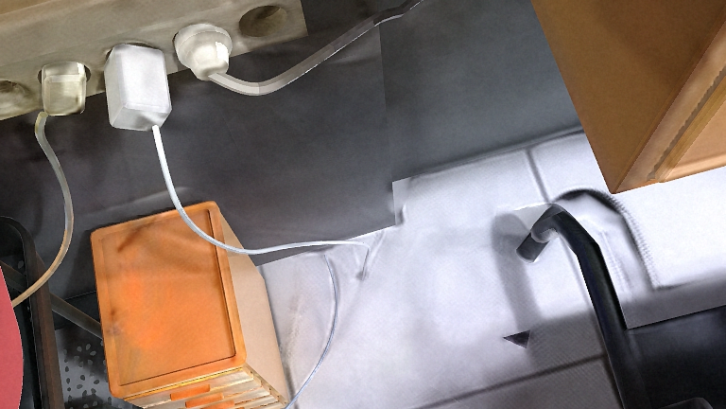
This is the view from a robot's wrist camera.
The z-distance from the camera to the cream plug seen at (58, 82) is 507 millimeters.
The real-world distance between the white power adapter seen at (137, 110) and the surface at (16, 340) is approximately 410 millimeters.
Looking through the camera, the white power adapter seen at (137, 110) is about 497 millimeters away.
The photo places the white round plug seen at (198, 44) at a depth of 513 millimeters.
